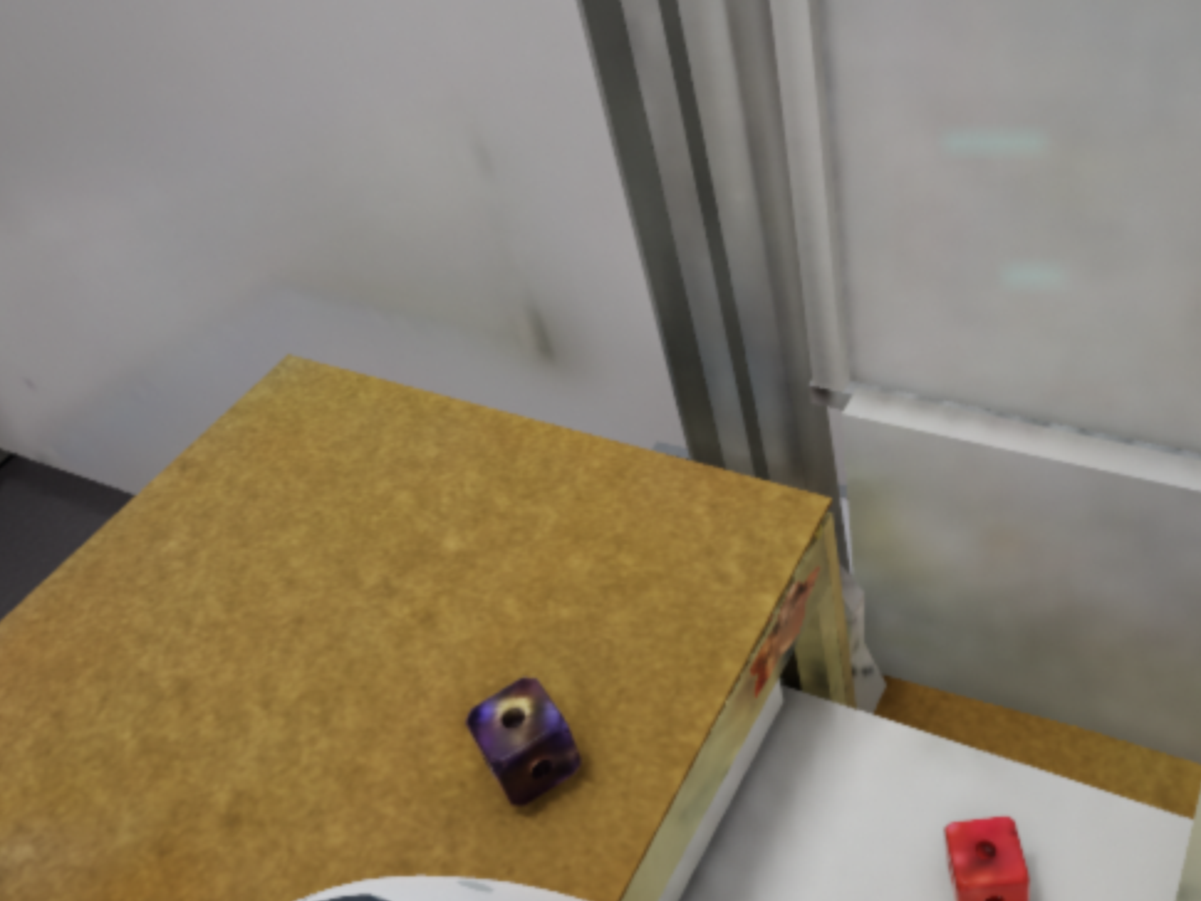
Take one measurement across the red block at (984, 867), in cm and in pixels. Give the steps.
Physical span ≈ 3.5 cm
Edges: (948, 872), (1024, 863)
Apparent span = sqrt((1024 - 948)^2 + (872 - 863)^2) = 77 px
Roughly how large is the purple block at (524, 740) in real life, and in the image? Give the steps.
Physical span ≈ 4.7 cm
Edges: (496, 693), (552, 786)
Apparent span = sqrt((552 - 496)^2 + (786 - 693)^2) = 109 px
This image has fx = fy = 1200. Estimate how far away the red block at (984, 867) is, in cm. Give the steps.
Depth = focal length * physical span / apparent span = 1200 * 3.5 / 77 = 54.5 cm
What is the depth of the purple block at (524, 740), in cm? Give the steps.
Depth = focal length * physical span / apparent span = 1200 * 4.7 / 109 = 51.7 cm
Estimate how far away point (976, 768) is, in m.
0.630
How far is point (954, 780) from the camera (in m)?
0.627
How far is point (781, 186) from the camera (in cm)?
58.8
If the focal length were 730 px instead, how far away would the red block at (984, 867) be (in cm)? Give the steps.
Depth = focal length * physical span / apparent span = 730 * 3.5 / 77 = 33.2 cm
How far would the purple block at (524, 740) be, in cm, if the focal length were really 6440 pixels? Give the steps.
Depth = focal length * physical span / apparent span = 6440 * 4.7 / 109 = 277.7 cm
